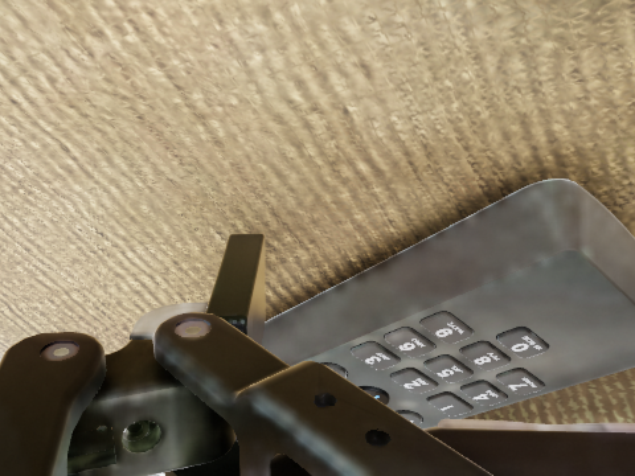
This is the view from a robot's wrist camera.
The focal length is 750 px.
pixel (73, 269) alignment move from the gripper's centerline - Left: 9.2 cm, down: 0.9 cm.
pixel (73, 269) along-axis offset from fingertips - 1.0 cm.
